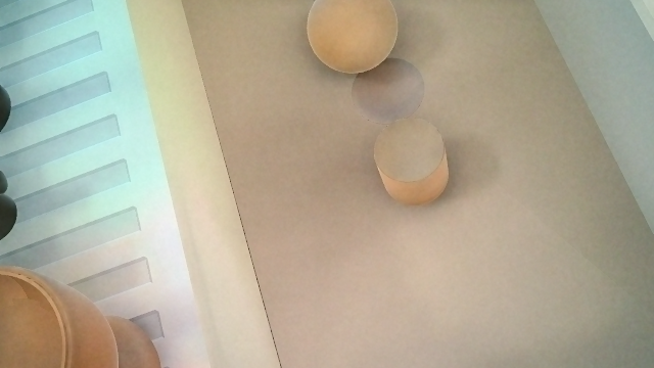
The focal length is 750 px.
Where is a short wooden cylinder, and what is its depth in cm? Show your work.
Location: (410, 159)
Opposite edges: (379, 172), (445, 150)
Apparent size = sqrt((445 - 379)**2 + (172 - 150)**2) = 70 px
True size ~ 2.8 cm
Depth = focal length * true size / apparent size = 750 * 2.8 / 70 = 30.0 cm
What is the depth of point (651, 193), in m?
0.285
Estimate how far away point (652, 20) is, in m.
0.234
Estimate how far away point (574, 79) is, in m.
0.329
